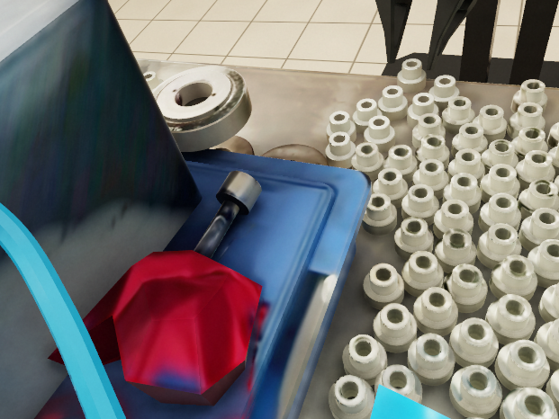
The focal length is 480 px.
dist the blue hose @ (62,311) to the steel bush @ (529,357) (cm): 27.3
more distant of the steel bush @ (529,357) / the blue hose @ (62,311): steel bush
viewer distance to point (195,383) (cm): 23.1
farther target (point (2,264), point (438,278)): point (438,278)
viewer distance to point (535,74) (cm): 92.2
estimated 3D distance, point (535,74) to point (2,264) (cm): 97.4
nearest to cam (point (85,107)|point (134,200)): point (85,107)
